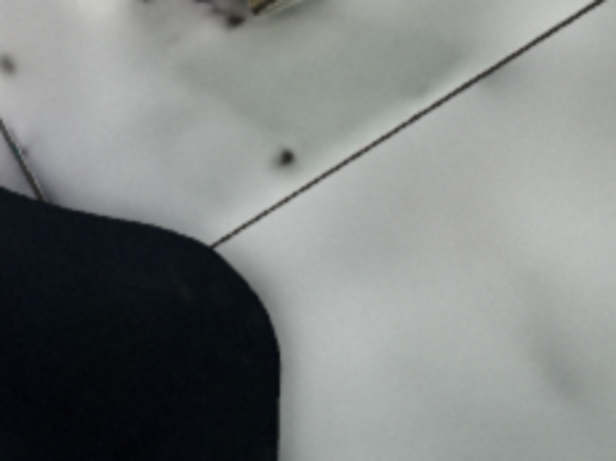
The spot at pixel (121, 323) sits 6.1 inches from the camera.
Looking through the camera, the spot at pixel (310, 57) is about 6.9 inches away.
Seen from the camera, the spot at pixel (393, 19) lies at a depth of 7.0 inches.
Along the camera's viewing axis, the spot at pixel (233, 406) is 6.0 inches out.
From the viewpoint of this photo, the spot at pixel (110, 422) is 5.8 inches away.
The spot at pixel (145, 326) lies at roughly 6.1 inches from the camera.
